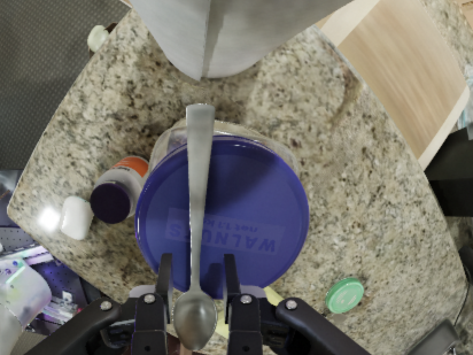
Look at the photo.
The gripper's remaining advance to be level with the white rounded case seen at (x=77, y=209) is 17.0 cm.
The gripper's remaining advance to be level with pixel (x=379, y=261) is 18.8 cm.
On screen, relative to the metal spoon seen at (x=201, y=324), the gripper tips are higher.
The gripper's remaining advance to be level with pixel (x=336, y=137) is 18.9 cm.
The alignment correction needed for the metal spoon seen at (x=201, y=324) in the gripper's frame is 0.2 cm to the right and 6.0 cm down.
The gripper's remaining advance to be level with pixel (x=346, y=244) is 18.9 cm.
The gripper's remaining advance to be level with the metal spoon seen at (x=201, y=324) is 1.0 cm.
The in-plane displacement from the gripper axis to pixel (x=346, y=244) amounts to 22.8 cm to the right and 10.3 cm down.
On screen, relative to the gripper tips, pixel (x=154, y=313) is lower.
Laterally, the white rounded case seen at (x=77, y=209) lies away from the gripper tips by 15.8 cm to the left.
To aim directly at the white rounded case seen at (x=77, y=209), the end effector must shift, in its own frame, down.
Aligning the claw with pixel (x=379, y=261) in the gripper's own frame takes 31.1 cm to the right and 14.5 cm down.
